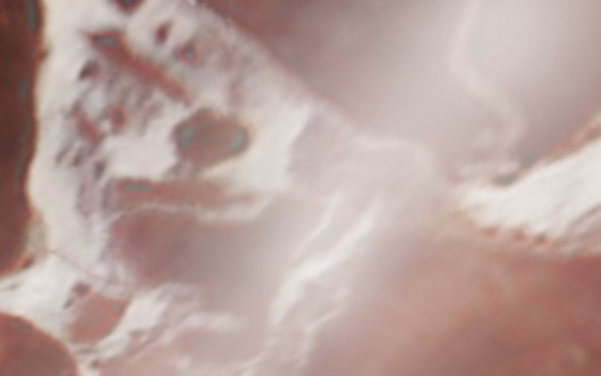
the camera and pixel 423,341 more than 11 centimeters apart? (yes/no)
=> yes
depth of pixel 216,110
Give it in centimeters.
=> 16.7 centimeters
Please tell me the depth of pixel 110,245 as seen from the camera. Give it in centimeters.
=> 18.0 centimeters
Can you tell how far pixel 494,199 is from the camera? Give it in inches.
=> 7.1 inches
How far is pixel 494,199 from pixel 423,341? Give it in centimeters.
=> 3.5 centimeters
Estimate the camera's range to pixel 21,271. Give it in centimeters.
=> 18.2 centimeters
